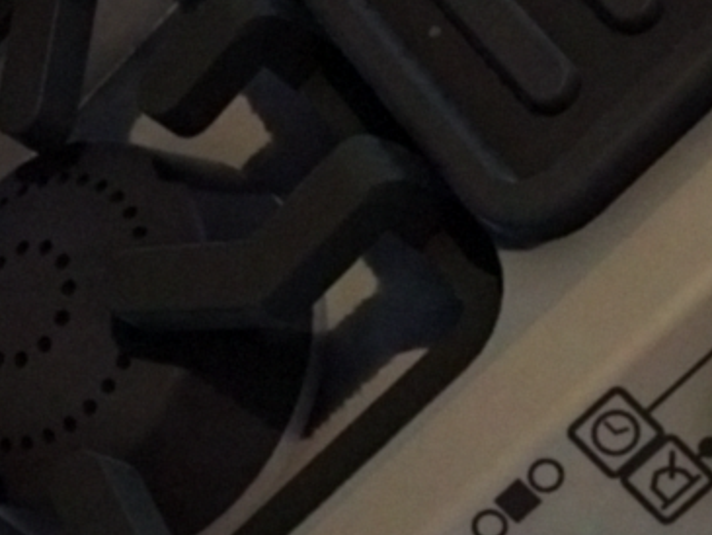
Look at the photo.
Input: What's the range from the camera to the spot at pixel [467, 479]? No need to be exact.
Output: 20 centimetres
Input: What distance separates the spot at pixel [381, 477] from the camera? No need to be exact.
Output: 21 centimetres
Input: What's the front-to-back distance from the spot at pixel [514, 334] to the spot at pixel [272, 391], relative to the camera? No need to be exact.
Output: 5 centimetres
